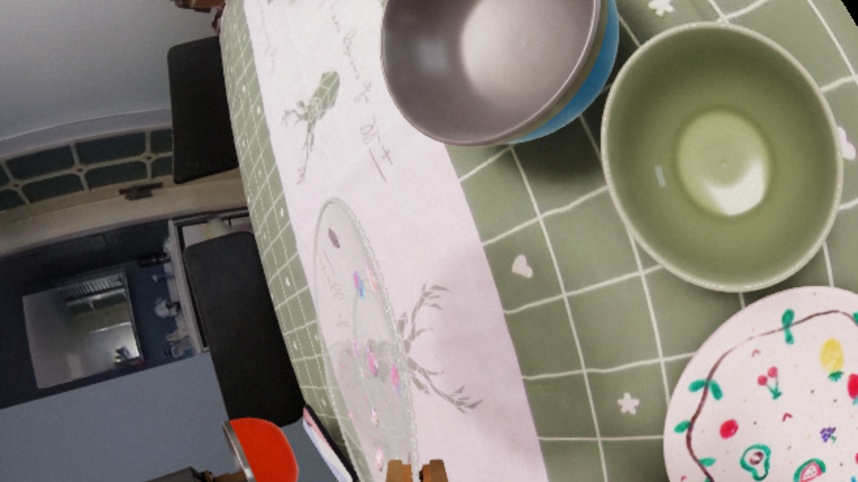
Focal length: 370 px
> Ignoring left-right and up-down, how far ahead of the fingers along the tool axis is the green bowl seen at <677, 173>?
5.3 cm
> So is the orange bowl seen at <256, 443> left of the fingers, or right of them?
left
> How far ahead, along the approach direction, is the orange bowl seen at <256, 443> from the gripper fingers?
20.6 cm
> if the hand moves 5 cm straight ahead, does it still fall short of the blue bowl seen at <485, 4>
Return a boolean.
true
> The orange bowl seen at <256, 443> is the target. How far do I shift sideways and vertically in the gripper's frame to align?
left by 16.2 cm, then down by 19.6 cm
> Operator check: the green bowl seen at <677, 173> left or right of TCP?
right
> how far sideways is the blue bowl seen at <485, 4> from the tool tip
right by 4.4 cm
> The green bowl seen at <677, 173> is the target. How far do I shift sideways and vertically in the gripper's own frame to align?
right by 11.6 cm, then up by 9.7 cm
